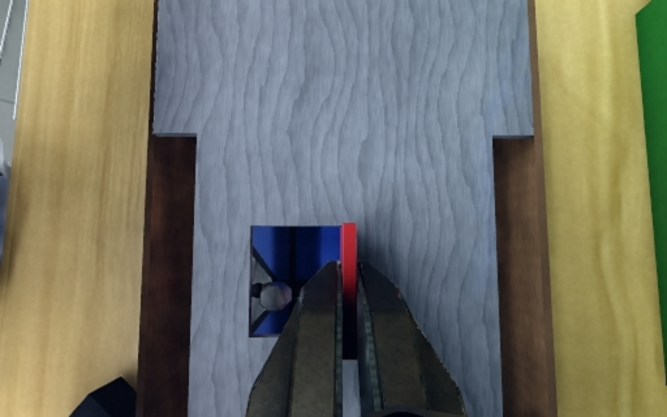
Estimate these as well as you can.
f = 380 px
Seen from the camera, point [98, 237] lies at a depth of nineteen centimetres.
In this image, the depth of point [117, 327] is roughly nineteen centimetres.
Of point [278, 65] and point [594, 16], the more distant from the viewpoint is point [594, 16].
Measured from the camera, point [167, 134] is twelve centimetres away.
